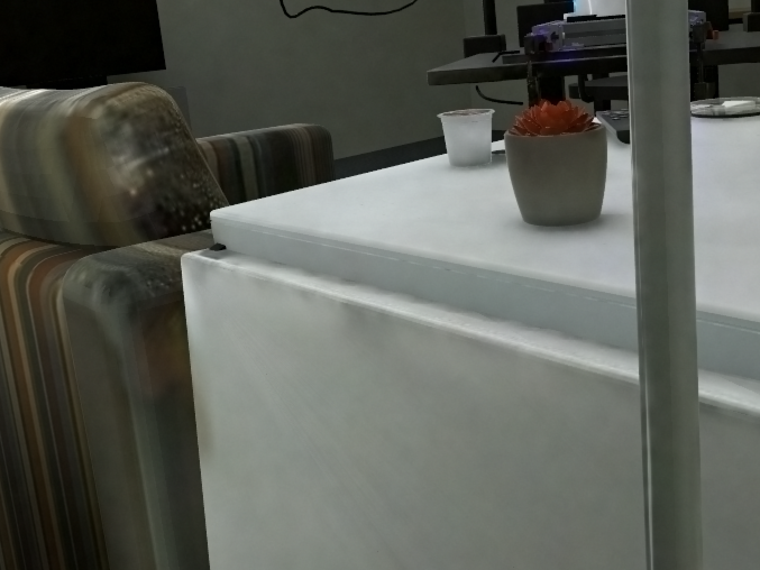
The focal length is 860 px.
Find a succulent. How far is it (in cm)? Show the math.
Position in the image: (576, 149)
Opposite edges: (555, 105), (555, 226)
Size in pixels = 226 - 105 = 121 px
Real size ≈ 7.1 cm
Distance from the camera = focal length · real size / size in pixels = 860 · 7.1 / 121 = 50.5 cm
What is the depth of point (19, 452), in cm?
92.3
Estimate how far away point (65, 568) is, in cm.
87.4
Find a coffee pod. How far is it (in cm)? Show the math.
Position in the image: (463, 123)
Opposite edges: (466, 110), (466, 166)
Size in pixels = 166 - 110 = 56 px
Real size ≈ 4.9 cm
Distance from the camera = focal length · real size / size in pixels = 860 · 4.9 / 56 = 75.2 cm
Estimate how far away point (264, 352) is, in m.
0.56
